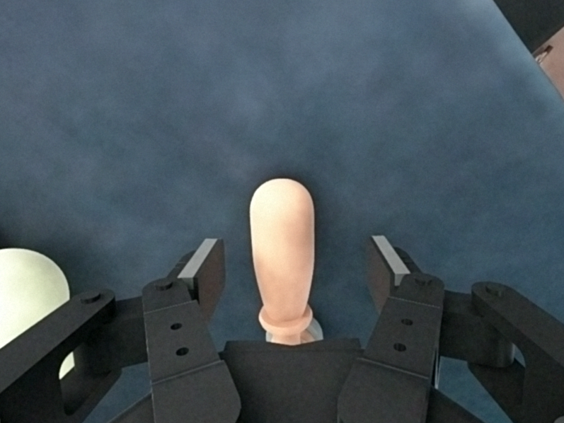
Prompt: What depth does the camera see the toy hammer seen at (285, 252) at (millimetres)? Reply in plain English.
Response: The scene depth at the toy hammer seen at (285, 252) is 148 mm.

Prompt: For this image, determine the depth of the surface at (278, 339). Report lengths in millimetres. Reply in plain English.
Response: The camera sees the surface at (278, 339) at a depth of 173 mm.

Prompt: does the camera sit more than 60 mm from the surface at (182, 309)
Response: Yes.

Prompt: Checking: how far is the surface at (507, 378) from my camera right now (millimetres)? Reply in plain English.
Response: The camera sees the surface at (507, 378) at a depth of 96 mm.

